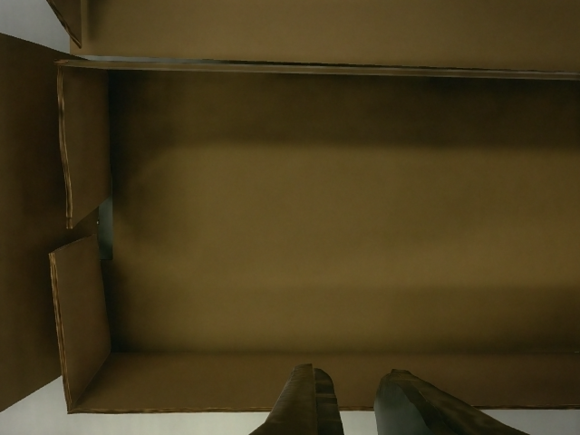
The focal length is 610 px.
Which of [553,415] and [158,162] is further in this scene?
[553,415]

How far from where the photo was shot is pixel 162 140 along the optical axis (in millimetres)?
189

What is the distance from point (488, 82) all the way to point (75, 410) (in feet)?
0.504

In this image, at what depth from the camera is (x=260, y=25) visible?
0.141 meters

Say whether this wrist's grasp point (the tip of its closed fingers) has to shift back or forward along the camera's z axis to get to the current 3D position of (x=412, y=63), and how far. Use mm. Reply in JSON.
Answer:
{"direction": "forward", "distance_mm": 38}

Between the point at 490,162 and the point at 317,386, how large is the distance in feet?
0.431

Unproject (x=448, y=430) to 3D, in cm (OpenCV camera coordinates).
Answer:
(1.9, 2.5, 7.3)

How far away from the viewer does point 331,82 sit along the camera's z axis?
19.2 centimetres

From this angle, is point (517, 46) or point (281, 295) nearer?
point (517, 46)

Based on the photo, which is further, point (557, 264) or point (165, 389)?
point (557, 264)

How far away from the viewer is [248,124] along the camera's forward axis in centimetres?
19.1

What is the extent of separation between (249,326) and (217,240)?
3.0 centimetres

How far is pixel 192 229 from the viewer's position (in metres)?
0.193

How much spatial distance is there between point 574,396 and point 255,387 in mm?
85

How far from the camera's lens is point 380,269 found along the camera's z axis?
7.86 inches

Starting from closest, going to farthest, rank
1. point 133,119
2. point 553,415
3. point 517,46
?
point 517,46, point 133,119, point 553,415

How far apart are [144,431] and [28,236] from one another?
0.269 ft

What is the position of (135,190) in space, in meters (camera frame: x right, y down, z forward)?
(-0.048, -0.008, 0.190)

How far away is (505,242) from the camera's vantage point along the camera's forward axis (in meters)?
0.202

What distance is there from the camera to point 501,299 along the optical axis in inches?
8.04

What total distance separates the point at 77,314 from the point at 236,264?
53 mm

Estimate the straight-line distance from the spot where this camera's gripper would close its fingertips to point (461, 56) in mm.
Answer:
80

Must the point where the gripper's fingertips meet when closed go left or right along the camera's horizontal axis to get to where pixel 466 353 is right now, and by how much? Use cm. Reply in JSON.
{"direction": "right", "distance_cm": 4.6}

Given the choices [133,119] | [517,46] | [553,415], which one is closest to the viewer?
[517,46]

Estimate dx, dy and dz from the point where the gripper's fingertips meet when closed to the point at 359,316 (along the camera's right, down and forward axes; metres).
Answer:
(0.011, 0.007, 0.093)

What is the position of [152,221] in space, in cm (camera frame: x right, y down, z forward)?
(-4.3, 0.1, 19.2)

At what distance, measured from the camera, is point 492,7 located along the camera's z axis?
0.145m
